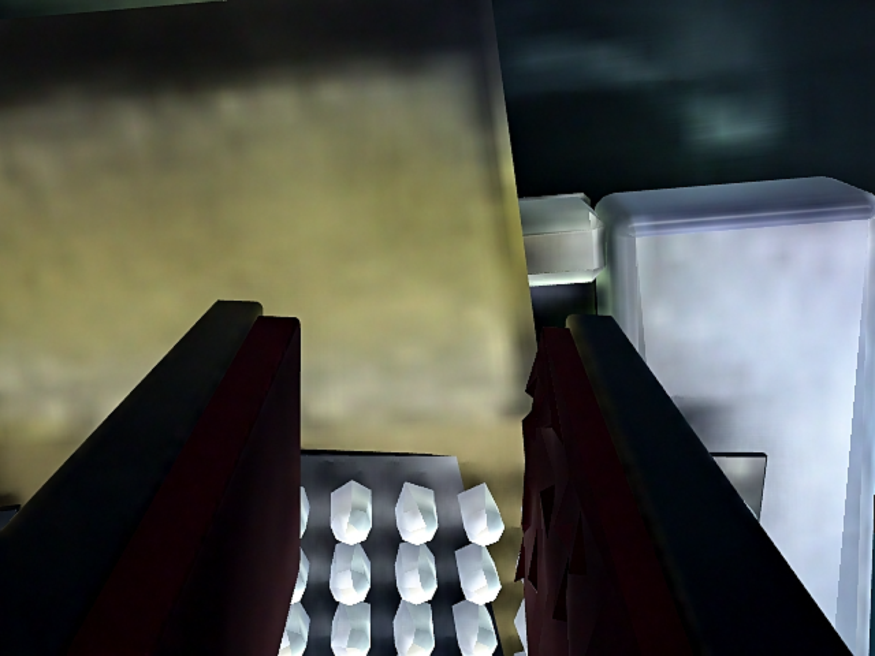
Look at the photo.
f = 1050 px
What forward distance along the tool axis separates the fingertips from the point at (367,101) in centimeters? Digits only. 3.7
How far do you have to raise or lower the gripper, in its own frame, to point straight at the point at (367,101) in centimeters? Digits only. Use signs: + is up. +2.3
Determine the axial distance between the fingertips and the point at (569,265). Answer in centimeters. Digits only. 5.1
Forward gap along the gripper's axis between gripper tips and the point at (714,427) in centimeters? Digits only. 4.8
